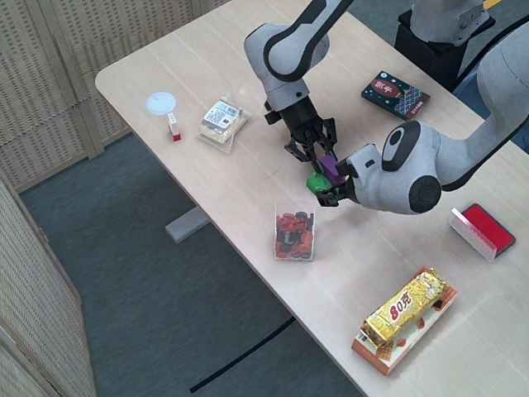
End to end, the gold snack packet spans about 0.6 ft.
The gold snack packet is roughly 0.2 ft across.
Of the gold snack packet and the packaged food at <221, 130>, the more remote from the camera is the packaged food.
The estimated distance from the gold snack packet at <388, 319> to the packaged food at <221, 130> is 2.0 ft.
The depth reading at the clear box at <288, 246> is 4.7 ft.
